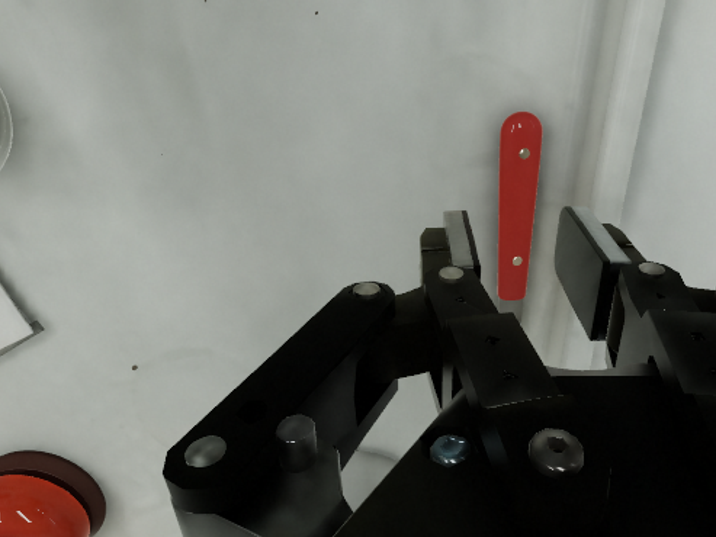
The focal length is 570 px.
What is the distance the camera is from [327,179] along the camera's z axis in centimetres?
25.8

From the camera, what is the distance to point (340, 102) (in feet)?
0.801

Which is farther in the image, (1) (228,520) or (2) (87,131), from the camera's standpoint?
(2) (87,131)

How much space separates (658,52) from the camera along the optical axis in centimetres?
23.6

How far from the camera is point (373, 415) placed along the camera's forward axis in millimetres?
118

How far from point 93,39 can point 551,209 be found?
20.8 cm

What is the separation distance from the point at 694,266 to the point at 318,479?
0.850ft

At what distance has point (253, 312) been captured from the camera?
285mm

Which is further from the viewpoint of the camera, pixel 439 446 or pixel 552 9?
pixel 552 9

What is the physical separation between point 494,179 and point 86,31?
0.592ft

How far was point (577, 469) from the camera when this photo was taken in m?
0.065

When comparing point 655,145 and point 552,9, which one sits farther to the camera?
point 655,145

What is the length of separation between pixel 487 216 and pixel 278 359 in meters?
0.182

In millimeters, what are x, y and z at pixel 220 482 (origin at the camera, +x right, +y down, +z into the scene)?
(-18, 29, 77)

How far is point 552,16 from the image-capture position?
0.748 ft

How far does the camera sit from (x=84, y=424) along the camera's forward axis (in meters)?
0.315

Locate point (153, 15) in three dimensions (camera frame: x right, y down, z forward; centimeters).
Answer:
(-8.1, -10.1, 23.4)
